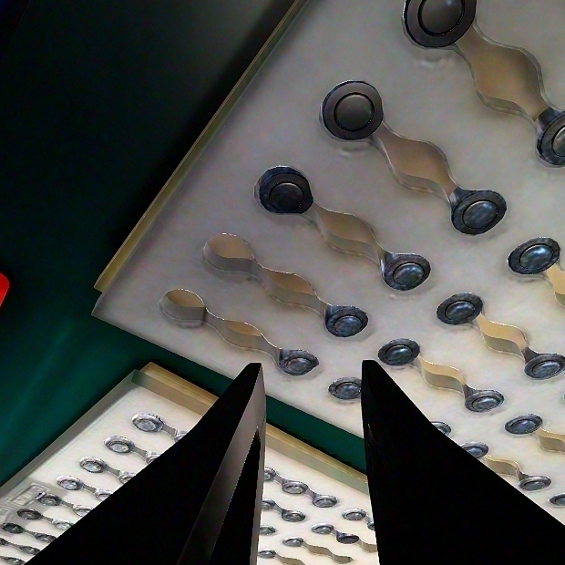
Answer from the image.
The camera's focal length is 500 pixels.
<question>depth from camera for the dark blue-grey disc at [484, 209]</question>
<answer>4.4 inches</answer>
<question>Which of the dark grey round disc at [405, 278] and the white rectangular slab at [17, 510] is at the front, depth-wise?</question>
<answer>the dark grey round disc</answer>
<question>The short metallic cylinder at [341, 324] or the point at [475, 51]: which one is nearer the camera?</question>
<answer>the point at [475, 51]</answer>
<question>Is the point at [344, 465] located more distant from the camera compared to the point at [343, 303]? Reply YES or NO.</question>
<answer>YES</answer>
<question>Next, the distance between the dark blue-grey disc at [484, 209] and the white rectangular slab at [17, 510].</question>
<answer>10.2 inches</answer>
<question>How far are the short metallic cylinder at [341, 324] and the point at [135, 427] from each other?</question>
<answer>4.2 inches</answer>
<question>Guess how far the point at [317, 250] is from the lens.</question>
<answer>4.7 inches</answer>
